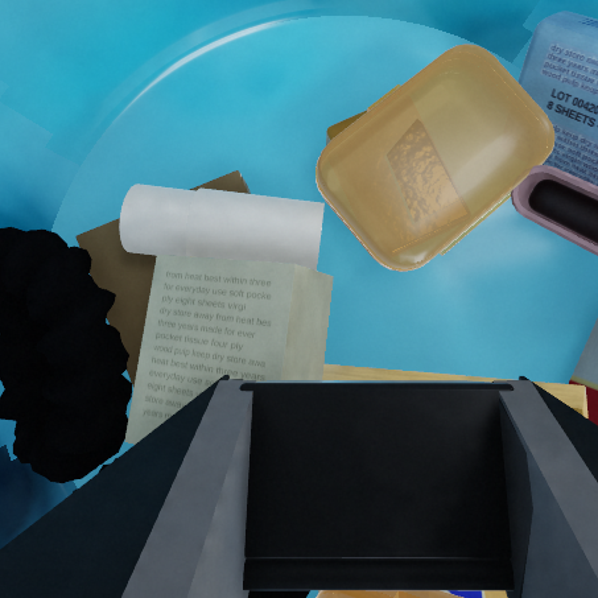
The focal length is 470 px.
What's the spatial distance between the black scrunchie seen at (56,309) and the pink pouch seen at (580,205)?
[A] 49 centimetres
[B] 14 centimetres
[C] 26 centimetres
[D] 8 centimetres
B
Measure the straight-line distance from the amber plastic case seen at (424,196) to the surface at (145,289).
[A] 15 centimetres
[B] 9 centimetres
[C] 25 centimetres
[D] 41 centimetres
B
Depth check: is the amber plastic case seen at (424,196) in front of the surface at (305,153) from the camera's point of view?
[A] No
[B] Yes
B
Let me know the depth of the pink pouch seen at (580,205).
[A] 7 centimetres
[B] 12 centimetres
B
